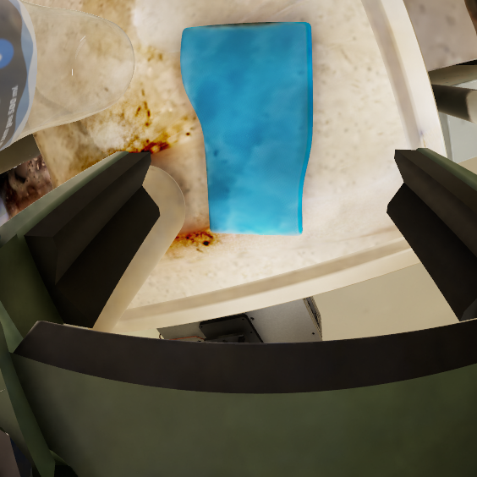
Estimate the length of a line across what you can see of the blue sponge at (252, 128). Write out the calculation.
True size ~ 6.2 cm
Opposite edges: (202, 128), (312, 128)
Size in the image = 312 - 202 = 110 px
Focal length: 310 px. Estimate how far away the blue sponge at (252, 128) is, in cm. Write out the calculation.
Depth = focal length * true size / size in the image = 310 * 6.2 / 110 = 17.5 cm
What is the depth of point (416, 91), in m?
0.172
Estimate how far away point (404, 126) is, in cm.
18.7
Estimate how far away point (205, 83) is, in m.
0.158
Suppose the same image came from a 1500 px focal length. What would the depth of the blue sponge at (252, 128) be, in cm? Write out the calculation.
Depth = focal length * true size / size in the image = 1500 * 6.2 / 110 = 84.5 cm
